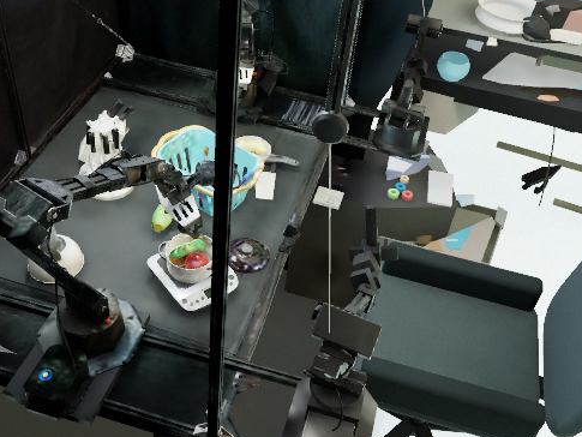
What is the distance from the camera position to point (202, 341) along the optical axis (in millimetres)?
1464

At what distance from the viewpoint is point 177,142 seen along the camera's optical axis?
1756 millimetres

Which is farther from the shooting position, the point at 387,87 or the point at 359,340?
the point at 387,87

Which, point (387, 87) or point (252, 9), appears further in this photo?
point (387, 87)

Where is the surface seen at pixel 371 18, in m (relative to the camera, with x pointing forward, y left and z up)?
(1.966, -0.236, 0.587)

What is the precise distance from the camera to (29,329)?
4.736 ft

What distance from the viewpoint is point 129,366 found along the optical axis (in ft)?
4.602

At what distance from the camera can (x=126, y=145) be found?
191.3 centimetres

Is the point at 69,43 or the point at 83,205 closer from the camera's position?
the point at 83,205

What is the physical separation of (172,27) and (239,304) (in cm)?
104.6

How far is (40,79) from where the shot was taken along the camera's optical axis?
1793mm

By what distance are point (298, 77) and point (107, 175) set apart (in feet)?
3.665

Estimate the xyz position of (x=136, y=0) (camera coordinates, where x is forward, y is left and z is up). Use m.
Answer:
(2.109, 0.489, 0.688)

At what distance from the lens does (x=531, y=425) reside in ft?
5.172

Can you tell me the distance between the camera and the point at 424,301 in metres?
1.895

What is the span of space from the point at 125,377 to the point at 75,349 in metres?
0.123

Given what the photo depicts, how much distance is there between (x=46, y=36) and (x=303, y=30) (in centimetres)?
74.2
